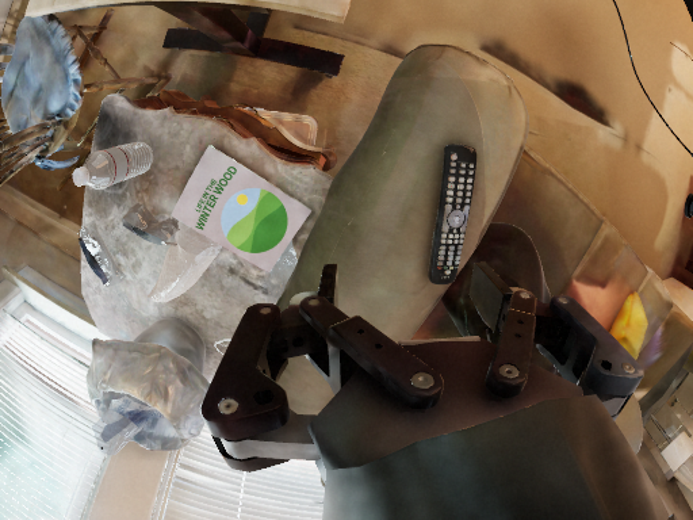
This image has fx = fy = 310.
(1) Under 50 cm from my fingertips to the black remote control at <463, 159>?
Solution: yes
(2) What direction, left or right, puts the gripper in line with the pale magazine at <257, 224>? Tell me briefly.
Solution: I'm going with left.
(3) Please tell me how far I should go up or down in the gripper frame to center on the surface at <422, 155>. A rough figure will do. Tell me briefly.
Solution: It's 5 cm up in the gripper's frame.
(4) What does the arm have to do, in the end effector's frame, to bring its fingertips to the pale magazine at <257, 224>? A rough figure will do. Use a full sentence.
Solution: The gripper should go 20 cm to the left, 8 cm down and 38 cm forward.
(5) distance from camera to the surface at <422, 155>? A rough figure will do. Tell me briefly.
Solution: Around 40 cm.
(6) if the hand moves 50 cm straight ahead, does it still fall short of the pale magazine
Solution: no
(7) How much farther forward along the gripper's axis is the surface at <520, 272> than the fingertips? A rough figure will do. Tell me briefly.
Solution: Around 27 cm to go.
